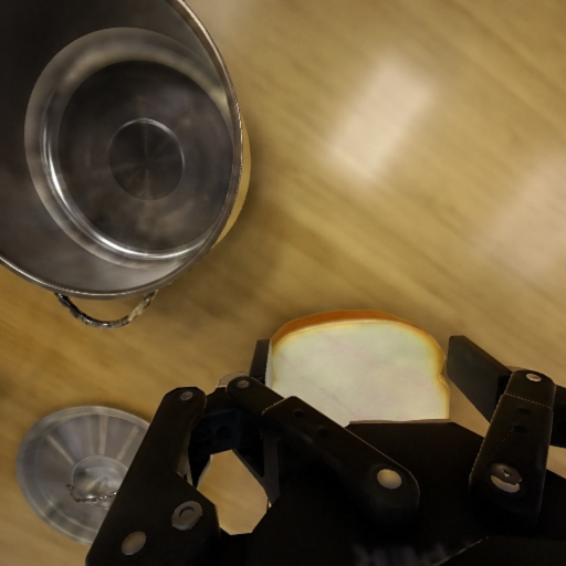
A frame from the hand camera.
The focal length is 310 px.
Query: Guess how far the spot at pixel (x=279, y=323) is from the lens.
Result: Depth: 19.0 centimetres.
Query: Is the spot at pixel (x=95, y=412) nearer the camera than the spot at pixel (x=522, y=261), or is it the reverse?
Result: It's the spot at pixel (x=522, y=261).
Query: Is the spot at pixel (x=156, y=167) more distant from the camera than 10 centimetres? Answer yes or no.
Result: yes
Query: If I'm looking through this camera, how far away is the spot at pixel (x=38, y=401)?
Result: Around 20.9 centimetres.
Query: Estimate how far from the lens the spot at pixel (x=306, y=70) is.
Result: It's roughly 15.6 centimetres from the lens.
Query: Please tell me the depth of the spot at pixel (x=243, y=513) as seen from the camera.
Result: About 22.7 centimetres from the camera.
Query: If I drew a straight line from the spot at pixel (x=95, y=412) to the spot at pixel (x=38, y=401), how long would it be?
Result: About 3.9 centimetres.
